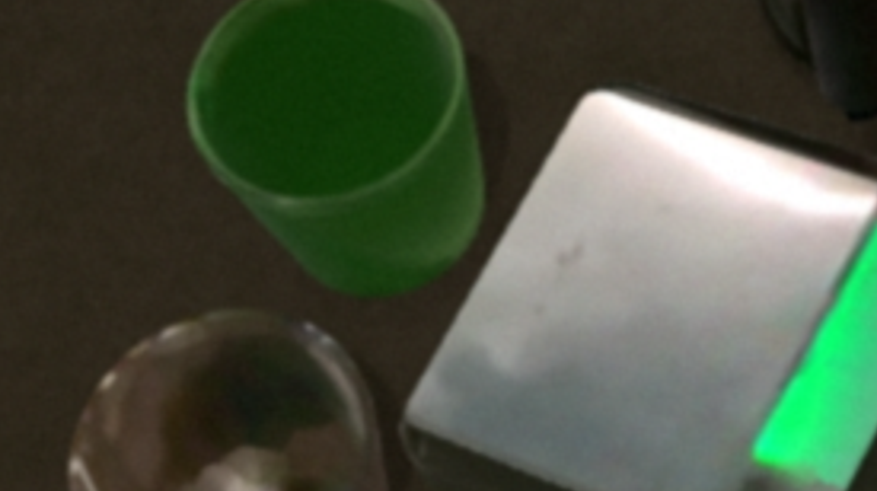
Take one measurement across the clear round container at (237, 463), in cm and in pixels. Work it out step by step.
Real size ≈ 9.2 cm
Opposite edges: (70, 470), (385, 470)
Size in the image = 385 - 70 = 315 px
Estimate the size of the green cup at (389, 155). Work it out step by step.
Real size ≈ 10.0 cm
Opposite edges: (243, 0), (471, 241)
Size in the image = √((471 - 243)² + (241 - 0)²) = 332 px
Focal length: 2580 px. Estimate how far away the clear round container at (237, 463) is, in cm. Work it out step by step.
Depth = focal length × real size / size in the image = 2580 × 9.2 / 315 = 75.4 cm
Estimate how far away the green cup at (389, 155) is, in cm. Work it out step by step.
Depth = focal length × real size / size in the image = 2580 × 10.0 / 332 = 77.7 cm
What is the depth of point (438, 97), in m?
0.80
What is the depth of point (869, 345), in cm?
70.4
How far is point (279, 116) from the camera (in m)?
0.80
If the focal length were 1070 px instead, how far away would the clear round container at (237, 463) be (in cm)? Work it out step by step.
Depth = focal length × real size / size in the image = 1070 × 9.2 / 315 = 31.3 cm
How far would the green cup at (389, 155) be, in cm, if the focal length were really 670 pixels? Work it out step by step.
Depth = focal length × real size / size in the image = 670 × 10.0 / 332 = 20.2 cm
